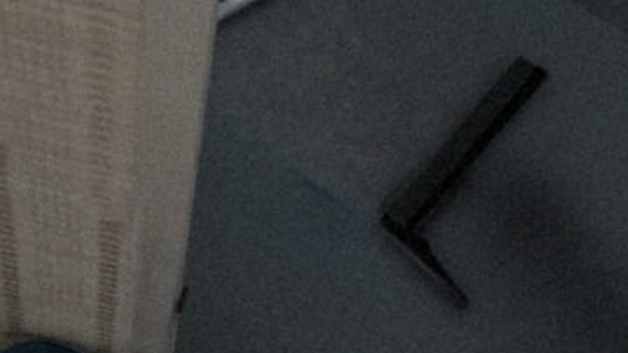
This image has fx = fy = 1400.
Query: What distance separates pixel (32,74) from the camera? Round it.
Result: 68 cm
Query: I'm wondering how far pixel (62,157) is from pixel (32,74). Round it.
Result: 8 cm
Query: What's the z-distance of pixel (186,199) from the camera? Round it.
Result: 77 cm
